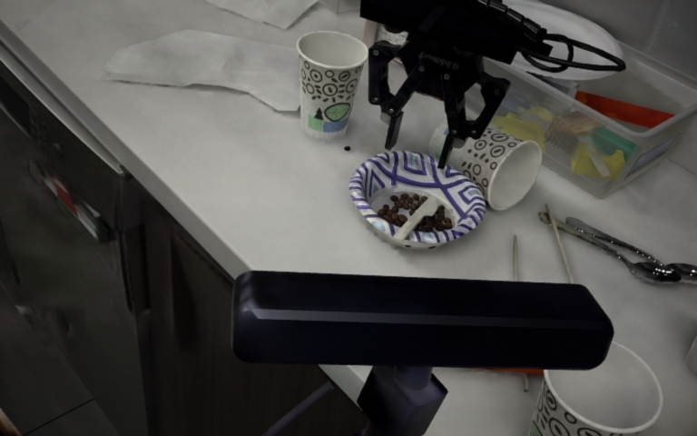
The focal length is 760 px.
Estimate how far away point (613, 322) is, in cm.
77.5
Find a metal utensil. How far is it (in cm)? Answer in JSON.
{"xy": [643, 272], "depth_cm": 83.8}
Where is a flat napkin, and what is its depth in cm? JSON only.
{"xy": [279, 68], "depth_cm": 107.3}
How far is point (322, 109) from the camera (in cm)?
92.2
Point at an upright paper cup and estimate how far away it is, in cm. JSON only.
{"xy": [328, 61], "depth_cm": 96.0}
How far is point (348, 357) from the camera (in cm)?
33.1
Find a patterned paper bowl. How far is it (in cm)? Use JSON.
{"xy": [437, 184], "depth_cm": 88.3}
